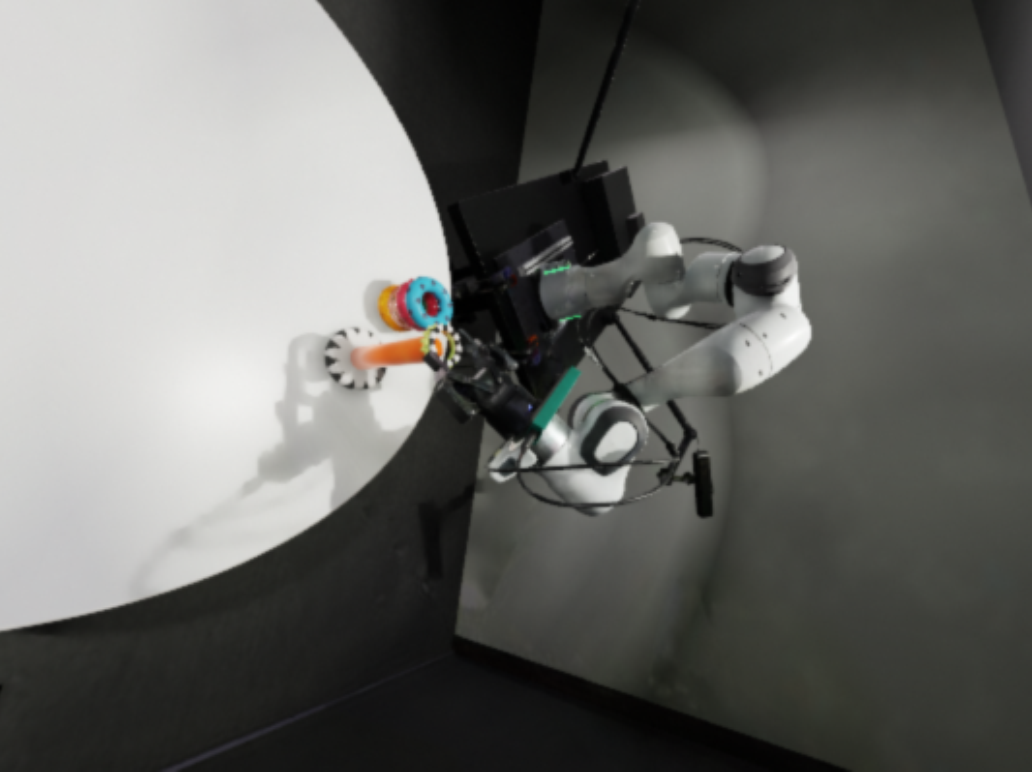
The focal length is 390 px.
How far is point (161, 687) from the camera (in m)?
1.18
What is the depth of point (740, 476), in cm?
174.4
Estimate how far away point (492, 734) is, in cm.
149.3
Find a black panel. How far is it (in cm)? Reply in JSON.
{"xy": [601, 192], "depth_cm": 146.6}
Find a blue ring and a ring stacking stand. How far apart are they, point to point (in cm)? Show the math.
Blue ring: at (411, 300), depth ≈ 65.1 cm
Ring stacking stand: at (357, 358), depth ≈ 62.0 cm
Offset across the image ≈ 12.4 cm
Depth offset = 65.1 - 62.0 = 3.1 cm
Distance = √(offset across the image² + depth offset²) = √(12.4² + 3.1²) = 12.8 cm
